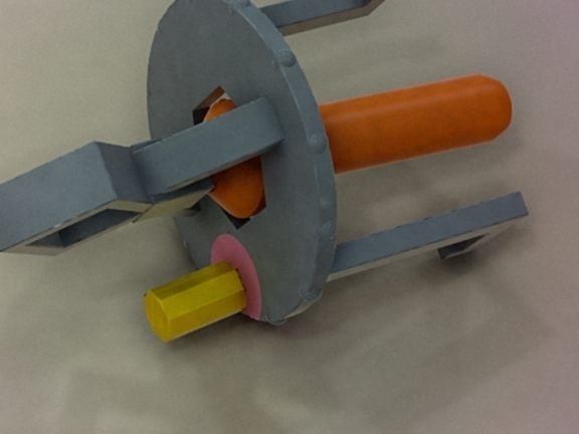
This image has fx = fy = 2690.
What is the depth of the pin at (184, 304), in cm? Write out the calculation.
Actual size ≈ 1.9 cm
Edge pixels: (148, 320), (242, 281)
Apparent size = √((242 - 148)² + (320 - 281)²) = 102 px
Distance from the camera = focal length · actual size / apparent size = 2690 · 1.9 / 102 = 50.1 cm
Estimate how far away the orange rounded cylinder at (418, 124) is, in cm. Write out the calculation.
Actual size ≈ 1.4 cm
Edge pixels: (410, 86), (425, 155)
Apparent size = √((425 - 410)² + (155 - 86)²) = 71 px
Distance from the camera = focal length · actual size / apparent size = 2690 · 1.4 / 71 = 53.0 cm
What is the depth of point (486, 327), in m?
0.520
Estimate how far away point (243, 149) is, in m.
0.489
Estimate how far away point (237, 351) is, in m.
0.518
